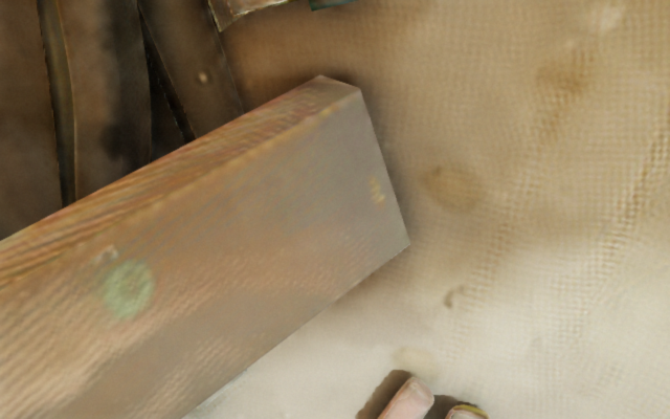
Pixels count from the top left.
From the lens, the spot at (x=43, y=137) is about 28.9 cm away.
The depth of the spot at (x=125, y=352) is 19.8 cm.
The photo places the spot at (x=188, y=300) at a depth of 21.0 cm.
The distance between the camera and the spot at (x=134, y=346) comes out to 20.0 cm.
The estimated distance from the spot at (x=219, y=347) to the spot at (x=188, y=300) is 1.8 cm.
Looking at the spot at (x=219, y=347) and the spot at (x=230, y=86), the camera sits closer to the spot at (x=219, y=347).
